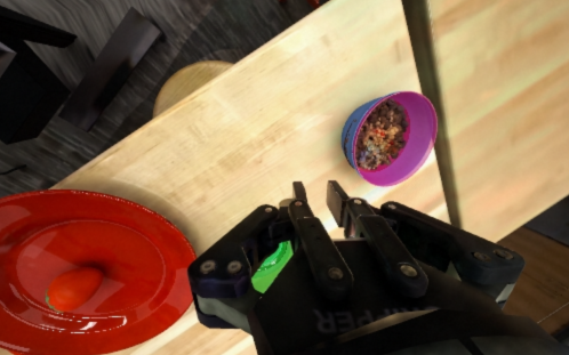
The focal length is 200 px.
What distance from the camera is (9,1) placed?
774 mm

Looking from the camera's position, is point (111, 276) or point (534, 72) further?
point (534, 72)

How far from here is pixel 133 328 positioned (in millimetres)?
299

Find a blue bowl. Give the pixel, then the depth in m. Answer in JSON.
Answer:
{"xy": [358, 115], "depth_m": 0.252}

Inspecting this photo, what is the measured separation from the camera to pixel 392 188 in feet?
1.17

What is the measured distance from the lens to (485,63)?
31.1 centimetres

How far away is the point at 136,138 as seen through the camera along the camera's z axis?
0.23 m

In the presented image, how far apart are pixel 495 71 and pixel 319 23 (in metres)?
0.30

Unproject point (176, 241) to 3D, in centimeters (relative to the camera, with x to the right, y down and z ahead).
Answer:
(-13.9, 8.2, 26.2)

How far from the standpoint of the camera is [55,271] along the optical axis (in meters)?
0.25

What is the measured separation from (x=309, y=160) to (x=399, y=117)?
13.5cm

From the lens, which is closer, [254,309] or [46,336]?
[254,309]

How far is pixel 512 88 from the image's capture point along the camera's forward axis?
342 millimetres

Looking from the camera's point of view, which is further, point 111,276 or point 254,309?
point 111,276

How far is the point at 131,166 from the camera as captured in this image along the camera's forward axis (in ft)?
0.78

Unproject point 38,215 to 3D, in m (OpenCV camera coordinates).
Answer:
(-0.261, 0.040, 0.214)

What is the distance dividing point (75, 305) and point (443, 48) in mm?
567

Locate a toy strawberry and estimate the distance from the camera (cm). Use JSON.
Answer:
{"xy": [66, 287], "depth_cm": 22.7}

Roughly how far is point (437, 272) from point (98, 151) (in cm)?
140.9
